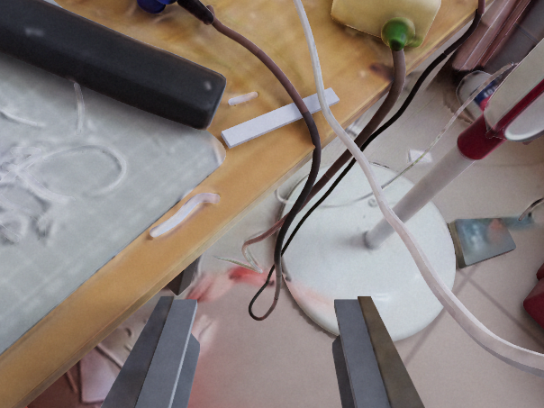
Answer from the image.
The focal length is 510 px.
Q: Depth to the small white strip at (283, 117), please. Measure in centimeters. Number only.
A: 24.8
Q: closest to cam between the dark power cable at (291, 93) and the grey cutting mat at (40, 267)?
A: grey cutting mat
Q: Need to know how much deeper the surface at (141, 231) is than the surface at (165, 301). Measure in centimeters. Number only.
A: 4.8
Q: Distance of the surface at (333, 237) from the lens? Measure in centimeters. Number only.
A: 100.8
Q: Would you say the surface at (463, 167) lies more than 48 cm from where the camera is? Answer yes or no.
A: Yes.
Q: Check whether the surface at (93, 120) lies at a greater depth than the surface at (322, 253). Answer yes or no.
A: No.
